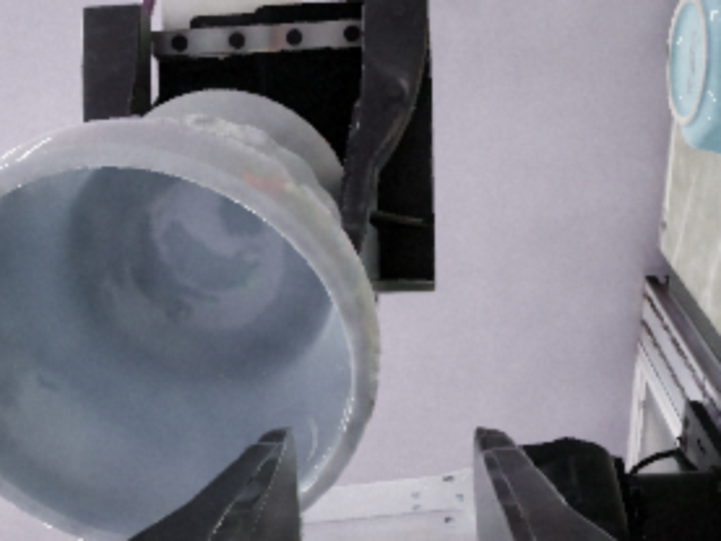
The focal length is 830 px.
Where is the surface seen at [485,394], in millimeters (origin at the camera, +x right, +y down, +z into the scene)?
(133, 132, 868)

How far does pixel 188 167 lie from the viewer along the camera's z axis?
5.43 inches

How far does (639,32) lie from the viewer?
715 millimetres

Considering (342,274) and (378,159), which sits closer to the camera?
(342,274)

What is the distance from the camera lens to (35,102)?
0.77m

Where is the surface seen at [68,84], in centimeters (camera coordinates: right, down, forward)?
(-25.8, -16.3, 75.9)

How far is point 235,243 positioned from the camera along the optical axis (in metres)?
0.22

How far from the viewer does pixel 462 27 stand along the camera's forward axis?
0.72m

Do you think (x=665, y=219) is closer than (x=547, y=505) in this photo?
No

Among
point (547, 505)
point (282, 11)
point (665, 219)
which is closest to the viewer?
point (547, 505)

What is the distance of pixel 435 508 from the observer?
0.53 m

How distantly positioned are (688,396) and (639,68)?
11.27 inches

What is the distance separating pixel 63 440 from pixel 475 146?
2.037 ft

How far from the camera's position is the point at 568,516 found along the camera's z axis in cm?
9.9

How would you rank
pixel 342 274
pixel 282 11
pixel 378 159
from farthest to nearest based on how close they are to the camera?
pixel 282 11 > pixel 378 159 > pixel 342 274

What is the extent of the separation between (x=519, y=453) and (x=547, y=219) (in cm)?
68.2

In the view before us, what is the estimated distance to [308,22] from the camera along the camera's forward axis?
29.4cm

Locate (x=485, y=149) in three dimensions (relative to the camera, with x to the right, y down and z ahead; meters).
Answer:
(0.114, -0.109, 0.763)

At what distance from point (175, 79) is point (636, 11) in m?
0.52

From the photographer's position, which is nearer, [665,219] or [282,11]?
[282,11]

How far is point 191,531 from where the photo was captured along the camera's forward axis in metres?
0.10

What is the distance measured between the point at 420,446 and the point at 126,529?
75.0 cm
